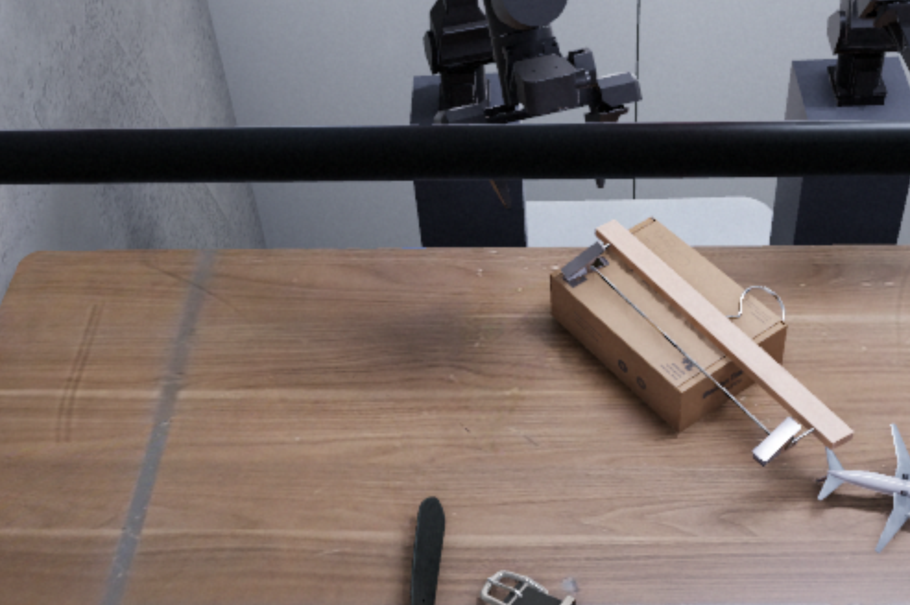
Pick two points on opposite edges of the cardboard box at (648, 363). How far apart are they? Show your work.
True span ~ 21.7 cm
Endpoints: (551, 273), (704, 416)
Span in the image = sqrt((704 - 551)**2 + (416 - 273)**2) = 209 px
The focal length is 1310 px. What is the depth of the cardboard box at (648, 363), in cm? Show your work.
Distance = focal length * true span / span in the image = 1310 * 21.7 / 209 = 136.0 cm
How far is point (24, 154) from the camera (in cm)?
36.2
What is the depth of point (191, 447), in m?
1.303
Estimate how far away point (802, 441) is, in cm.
127.5
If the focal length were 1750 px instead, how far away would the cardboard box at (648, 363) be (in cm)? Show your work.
Distance = focal length * true span / span in the image = 1750 * 21.7 / 209 = 181.7 cm
